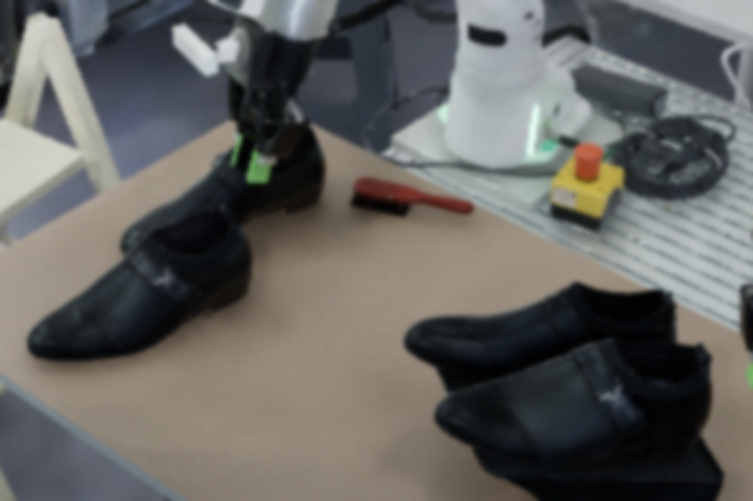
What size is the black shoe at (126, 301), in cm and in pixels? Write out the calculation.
Actual size ≈ 27.6 cm
Edges: (29, 353), (248, 237)
Apparent size = √((248 - 29)² + (353 - 237)²) = 248 px
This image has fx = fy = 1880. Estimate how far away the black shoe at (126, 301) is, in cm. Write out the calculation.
Distance = focal length × actual size / apparent size = 1880 × 27.6 / 248 = 209.2 cm
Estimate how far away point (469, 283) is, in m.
2.17
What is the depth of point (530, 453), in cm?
173.8
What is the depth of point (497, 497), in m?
1.88
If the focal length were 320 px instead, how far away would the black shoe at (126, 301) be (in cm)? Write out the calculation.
Distance = focal length × actual size / apparent size = 320 × 27.6 / 248 = 35.6 cm
